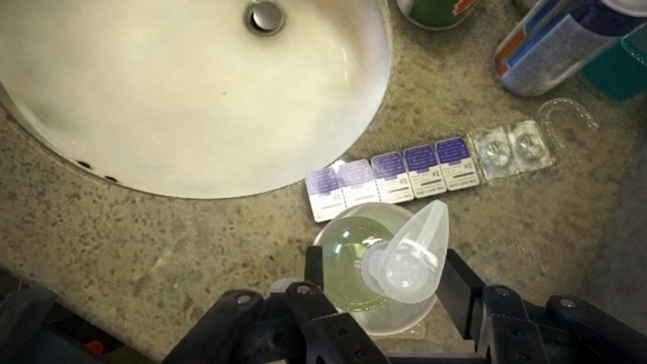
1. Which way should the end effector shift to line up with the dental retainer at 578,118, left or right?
Right!
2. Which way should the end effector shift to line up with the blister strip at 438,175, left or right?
Right!
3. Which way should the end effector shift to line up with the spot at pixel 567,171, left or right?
Right!
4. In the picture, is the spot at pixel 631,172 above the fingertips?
Yes.
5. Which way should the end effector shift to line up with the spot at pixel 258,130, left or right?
Left!
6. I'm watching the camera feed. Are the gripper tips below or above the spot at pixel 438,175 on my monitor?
In the picture, the gripper tips are below the spot at pixel 438,175.
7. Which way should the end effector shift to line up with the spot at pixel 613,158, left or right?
Right!
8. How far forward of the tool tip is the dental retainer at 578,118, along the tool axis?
Around 17.7 cm forward.
